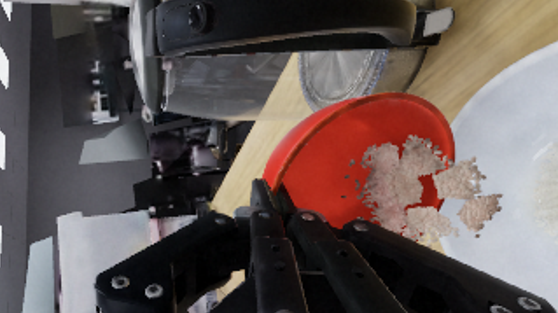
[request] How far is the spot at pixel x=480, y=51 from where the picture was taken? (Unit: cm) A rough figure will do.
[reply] 30 cm
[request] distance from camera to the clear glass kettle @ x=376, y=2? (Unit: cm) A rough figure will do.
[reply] 24 cm
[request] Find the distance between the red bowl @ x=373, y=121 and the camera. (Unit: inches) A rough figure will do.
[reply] 8 in
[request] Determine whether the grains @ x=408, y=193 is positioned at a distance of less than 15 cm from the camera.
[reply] no
